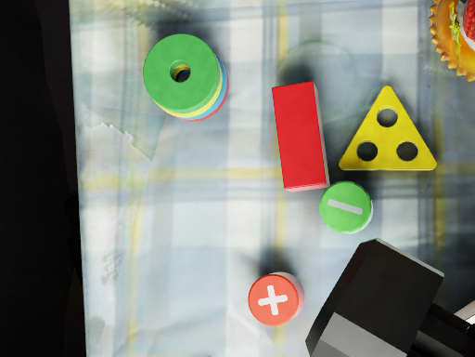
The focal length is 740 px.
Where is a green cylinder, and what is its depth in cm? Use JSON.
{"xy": [351, 198], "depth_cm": 39.5}
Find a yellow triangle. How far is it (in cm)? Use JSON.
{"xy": [404, 131], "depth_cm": 41.4}
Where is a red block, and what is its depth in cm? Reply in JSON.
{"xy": [300, 148], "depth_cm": 40.8}
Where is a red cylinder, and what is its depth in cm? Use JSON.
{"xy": [265, 294], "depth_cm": 40.1}
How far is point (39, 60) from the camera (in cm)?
128.0
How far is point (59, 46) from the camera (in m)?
1.297
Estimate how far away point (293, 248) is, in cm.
43.0
